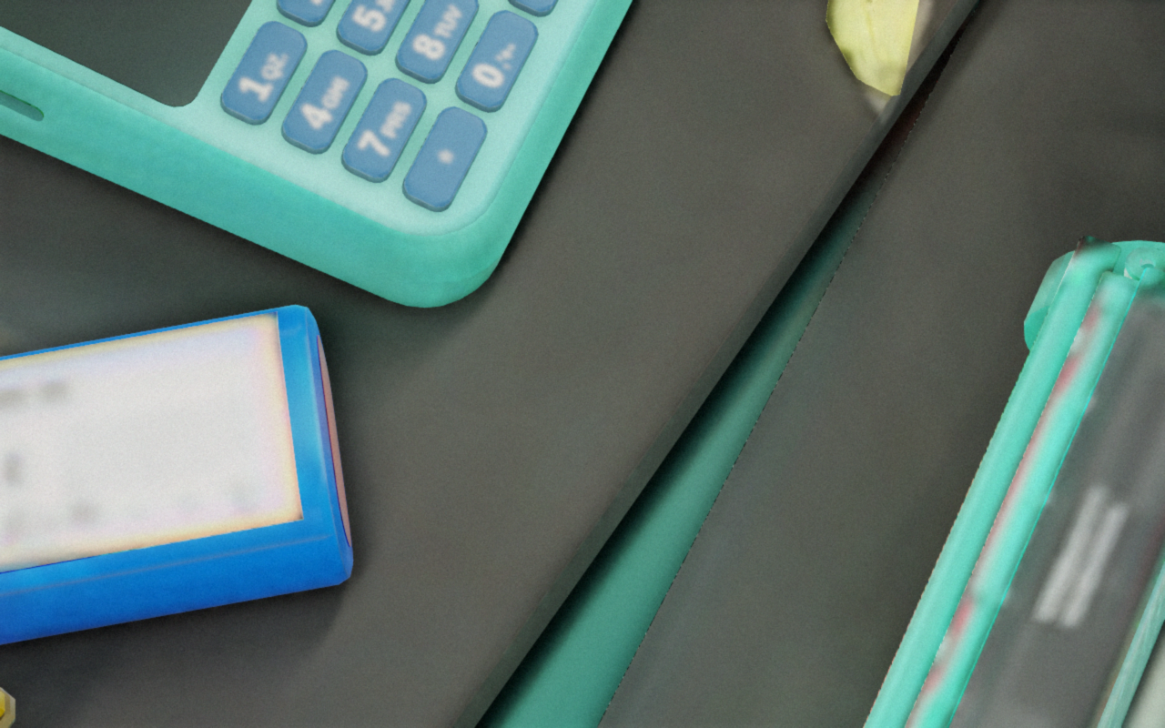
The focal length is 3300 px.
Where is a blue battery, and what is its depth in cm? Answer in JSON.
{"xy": [162, 480], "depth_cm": 39.4}
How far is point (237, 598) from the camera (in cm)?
39.8
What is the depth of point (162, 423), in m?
0.40
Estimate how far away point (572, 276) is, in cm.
42.6
